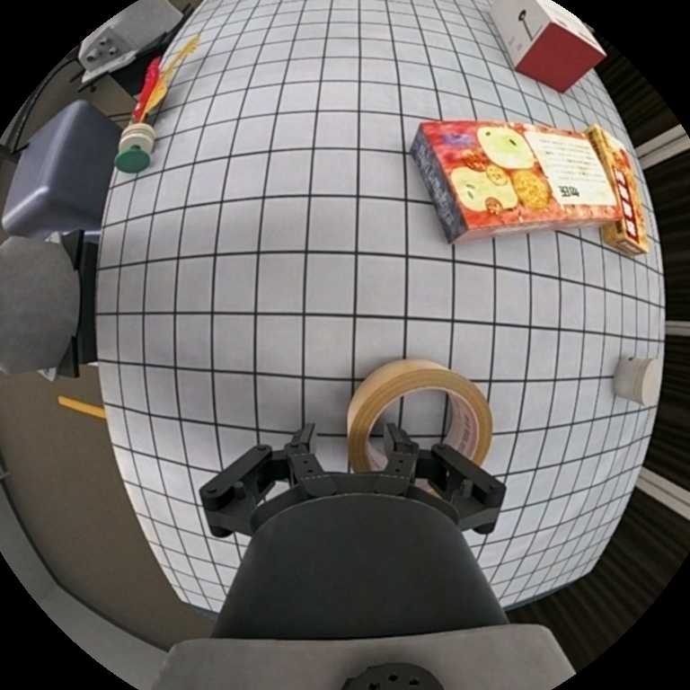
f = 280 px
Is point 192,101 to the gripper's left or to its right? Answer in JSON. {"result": "left"}
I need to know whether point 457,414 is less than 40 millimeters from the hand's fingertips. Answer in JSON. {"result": false}
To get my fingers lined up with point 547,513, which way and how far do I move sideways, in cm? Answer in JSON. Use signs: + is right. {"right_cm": 23.4}
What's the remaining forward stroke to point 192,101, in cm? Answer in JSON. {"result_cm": 2.1}
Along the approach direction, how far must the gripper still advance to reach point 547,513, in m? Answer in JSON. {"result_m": 0.017}
